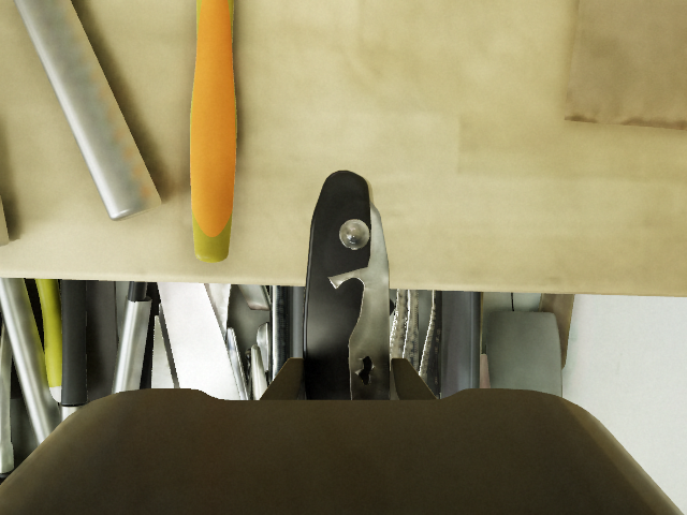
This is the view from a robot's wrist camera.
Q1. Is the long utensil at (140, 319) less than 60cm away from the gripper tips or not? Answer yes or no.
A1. Yes

